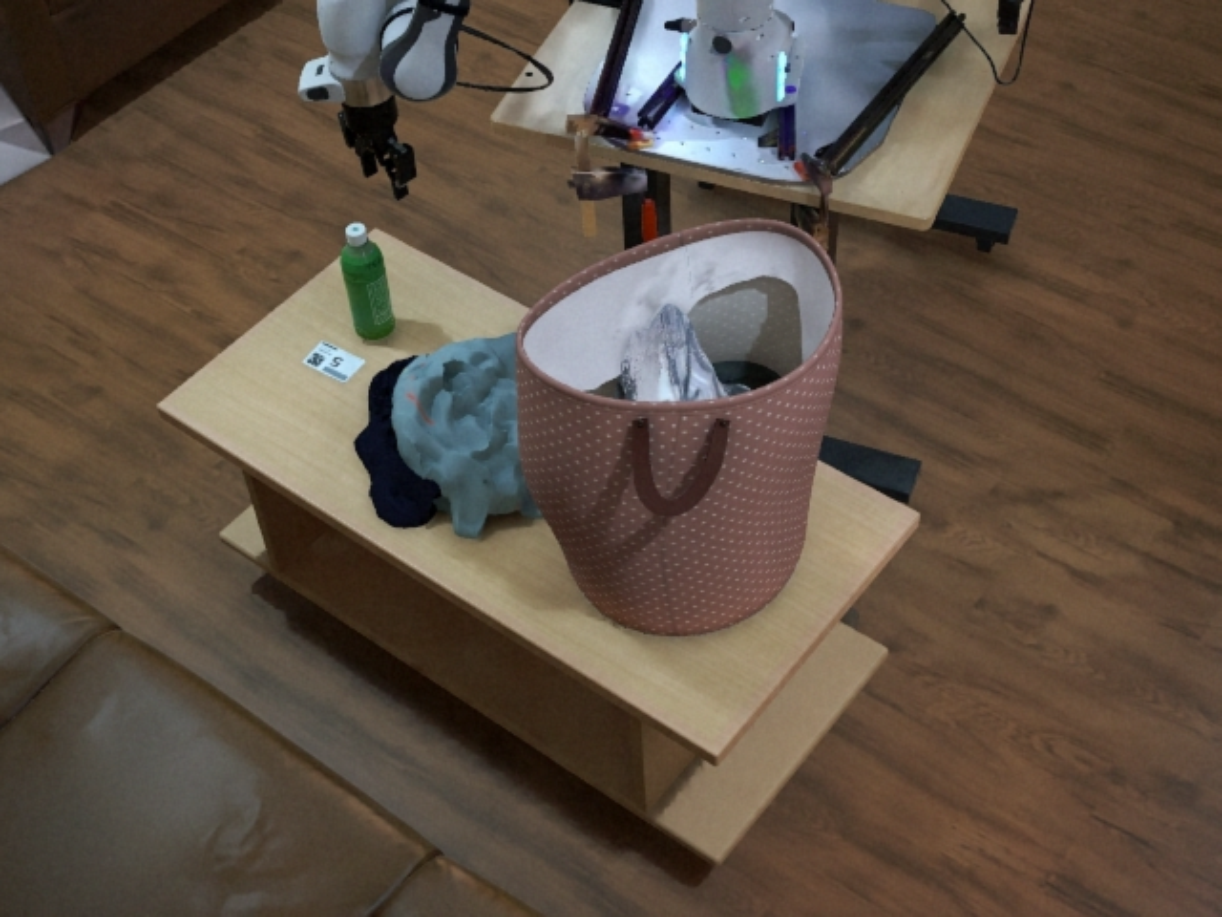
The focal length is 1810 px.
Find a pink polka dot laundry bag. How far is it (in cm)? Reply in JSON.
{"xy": [716, 472], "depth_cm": 210.0}
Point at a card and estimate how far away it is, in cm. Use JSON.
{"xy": [342, 365], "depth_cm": 278.2}
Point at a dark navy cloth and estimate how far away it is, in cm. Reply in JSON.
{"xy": [398, 503], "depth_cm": 256.7}
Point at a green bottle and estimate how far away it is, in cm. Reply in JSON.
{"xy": [373, 276], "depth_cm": 271.5}
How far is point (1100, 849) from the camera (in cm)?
267.8
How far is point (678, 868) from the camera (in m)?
2.69
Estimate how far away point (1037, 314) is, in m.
3.42
